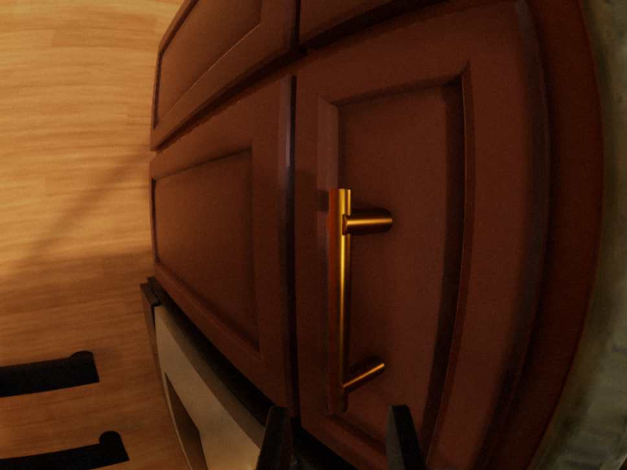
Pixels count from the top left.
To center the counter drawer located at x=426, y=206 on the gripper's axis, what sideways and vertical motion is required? You'd go 4.0 centimetres to the right and 6.8 centimetres up.
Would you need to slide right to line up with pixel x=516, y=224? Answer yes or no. yes
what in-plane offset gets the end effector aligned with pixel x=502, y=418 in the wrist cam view 7.4 centimetres to the right and 1.8 centimetres down.
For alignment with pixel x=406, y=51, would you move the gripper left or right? The answer is right.
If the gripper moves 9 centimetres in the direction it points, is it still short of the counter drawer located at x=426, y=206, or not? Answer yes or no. no
